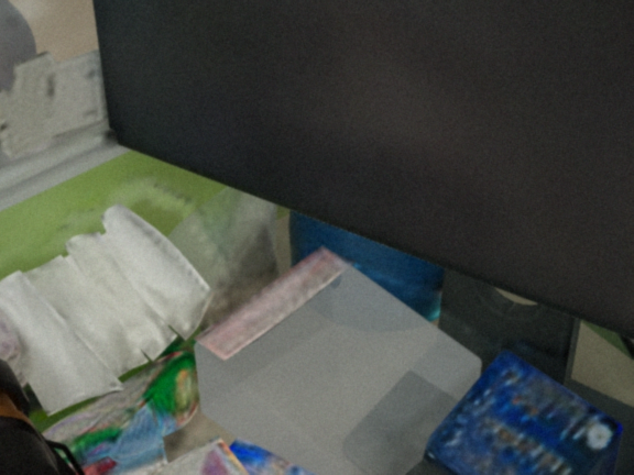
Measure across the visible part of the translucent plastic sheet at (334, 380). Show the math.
Physical size ≈ 15.9 cm
Edges: (239, 305), (424, 451)
Apparent size = √((424 − 239)² + (451 − 305)²) = 236 px
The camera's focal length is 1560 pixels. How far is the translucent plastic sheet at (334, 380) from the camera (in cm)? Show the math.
Distance = focal length × physical size ÷ apparent size = 1560 × 15.9 ÷ 236 = 105.1 cm
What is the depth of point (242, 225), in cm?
113.6
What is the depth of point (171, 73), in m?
1.007
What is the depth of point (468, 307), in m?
1.074
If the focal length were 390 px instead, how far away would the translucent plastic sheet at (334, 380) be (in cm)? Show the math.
Distance = focal length × physical size ÷ apparent size = 390 × 15.9 ÷ 236 = 26.3 cm
